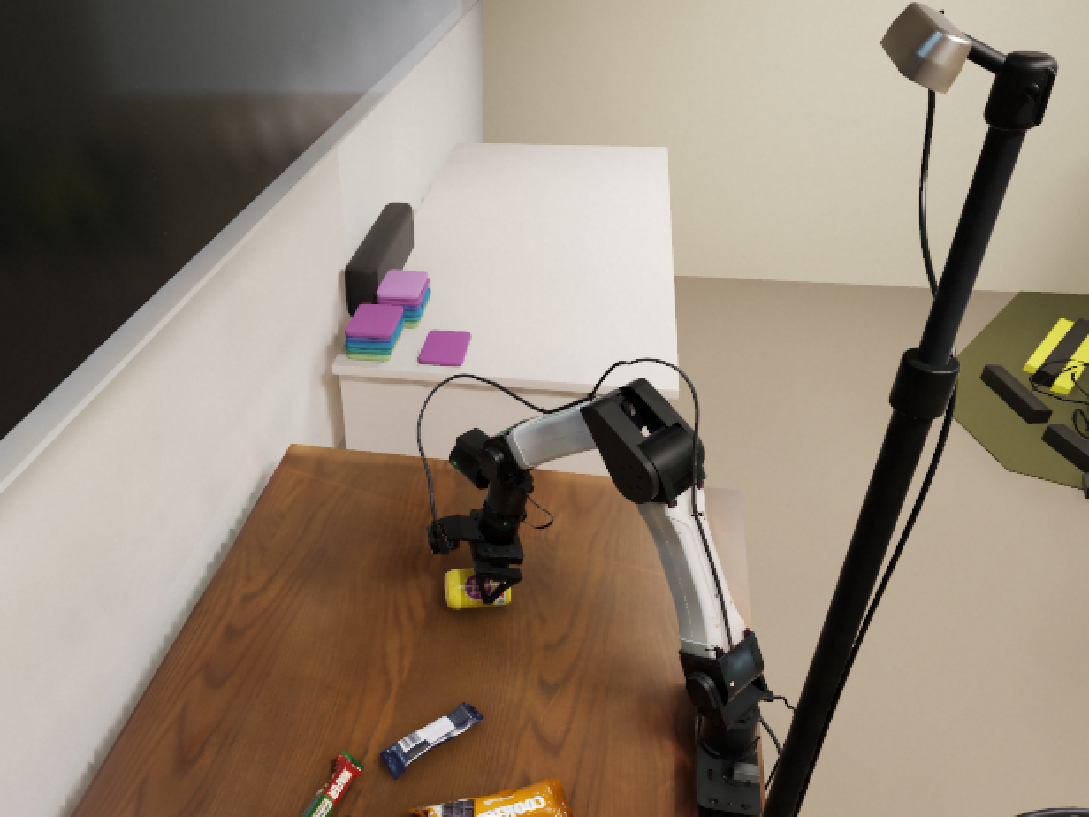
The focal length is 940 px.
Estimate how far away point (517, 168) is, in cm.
310.8
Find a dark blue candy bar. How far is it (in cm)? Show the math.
Position in the image: (441, 733)
Edges: (387, 767), (473, 707)
Apparent span = sqrt((473 - 387)^2 + (767 - 707)^2) = 105 px
Physical span: about 14.3 cm
Depth = focal length * physical span / apparent span = 940 * 14.3 / 105 = 128.0 cm
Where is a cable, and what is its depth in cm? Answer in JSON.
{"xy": [930, 476], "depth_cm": 60.6}
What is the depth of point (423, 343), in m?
2.120
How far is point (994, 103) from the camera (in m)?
0.494
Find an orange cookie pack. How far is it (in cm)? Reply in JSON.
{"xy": [499, 814], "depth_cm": 108.5}
